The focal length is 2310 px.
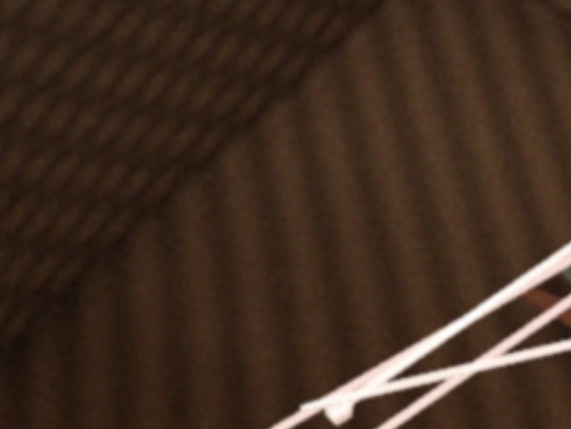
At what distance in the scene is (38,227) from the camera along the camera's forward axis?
480mm

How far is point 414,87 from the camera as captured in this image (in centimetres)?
54.1

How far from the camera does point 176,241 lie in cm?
51.0

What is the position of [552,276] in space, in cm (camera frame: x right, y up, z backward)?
(5.8, -1.4, -50.2)

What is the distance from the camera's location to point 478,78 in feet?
1.78

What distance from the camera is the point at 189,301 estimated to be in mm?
499

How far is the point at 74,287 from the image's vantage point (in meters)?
0.50

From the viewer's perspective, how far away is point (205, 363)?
0.49m

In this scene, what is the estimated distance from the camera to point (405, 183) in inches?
20.50

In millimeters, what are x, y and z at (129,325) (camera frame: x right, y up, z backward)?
(-33, -24, -495)

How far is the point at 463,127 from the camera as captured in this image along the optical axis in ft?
1.75

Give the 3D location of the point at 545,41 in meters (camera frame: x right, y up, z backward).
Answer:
(0.062, 0.041, -0.550)
